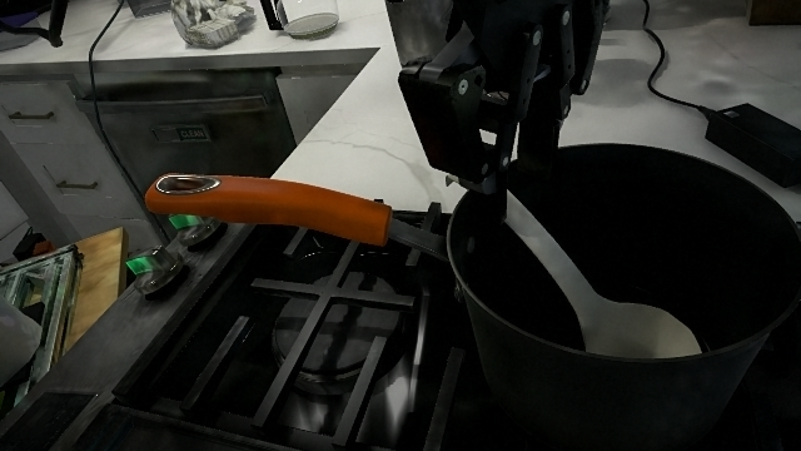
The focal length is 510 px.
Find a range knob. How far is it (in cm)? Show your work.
Location: (152, 264)
Edge pixels: (135, 274), (183, 258)
Span in the image = sqrt((183 - 135)**2 + (274 - 258)**2) = 51 px
Actual span ~ 5.2 cm
Distance = focal length * actual span / span in the image = 510 * 5.2 / 51 = 52.0 cm
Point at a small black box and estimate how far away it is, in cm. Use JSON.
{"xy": [781, 154], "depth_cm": 47.2}
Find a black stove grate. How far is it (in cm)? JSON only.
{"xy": [137, 376], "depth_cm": 38.5}
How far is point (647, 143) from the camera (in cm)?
57.5
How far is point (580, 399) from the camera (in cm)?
23.8
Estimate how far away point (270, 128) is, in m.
1.210
